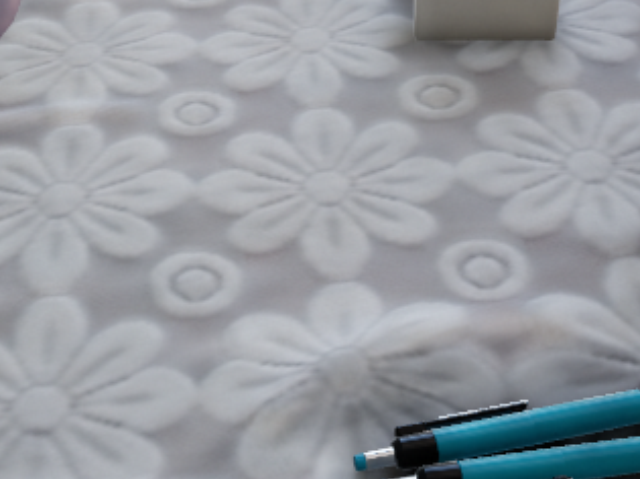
**Question:** checking depth order, the spot at pixel (230, 137) or the spot at pixel (317, 388) nearer the camera? Format: JSON
**Answer:** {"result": "spot at pixel (317, 388)"}

**Question:** checking depth order, the spot at pixel (590, 471) or the spot at pixel (116, 112) nearer the camera? Format: JSON
**Answer:** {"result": "spot at pixel (590, 471)"}

**Question:** checking depth order, the spot at pixel (368, 128) or the spot at pixel (328, 270) nearer the camera? Format: JSON
**Answer:** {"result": "spot at pixel (328, 270)"}

**Question:** Can you tell how far the spot at pixel (228, 86) is from the camera, in m? Format: JSON
**Answer:** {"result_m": 0.49}

